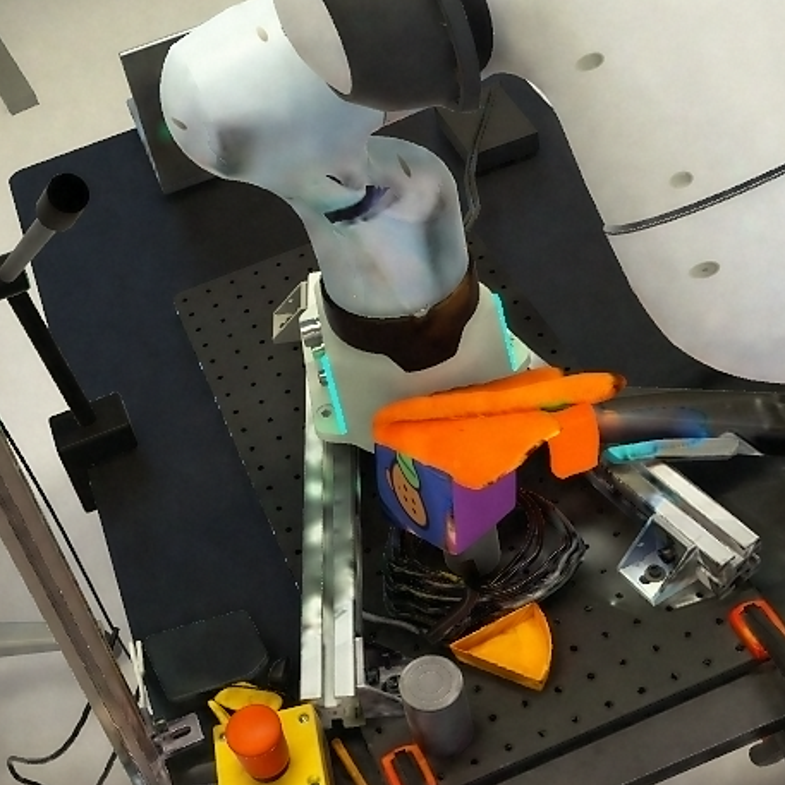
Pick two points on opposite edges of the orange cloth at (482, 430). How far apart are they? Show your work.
Actual span ≈ 16.4 cm
Edge pixels: (381, 443), (595, 417)
Span in pixels = √((595 − 381)² + (443 − 417)²) = 216 px
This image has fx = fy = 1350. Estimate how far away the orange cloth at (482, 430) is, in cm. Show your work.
Distance = focal length × actual span / span in pixels = 1350 × 16.4 / 216 = 102.5 cm
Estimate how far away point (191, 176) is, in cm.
151.0
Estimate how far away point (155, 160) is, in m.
1.472
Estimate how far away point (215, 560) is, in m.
1.116
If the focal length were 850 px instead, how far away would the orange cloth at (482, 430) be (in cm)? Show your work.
Distance = focal length × actual span / span in pixels = 850 × 16.4 / 216 = 64.5 cm
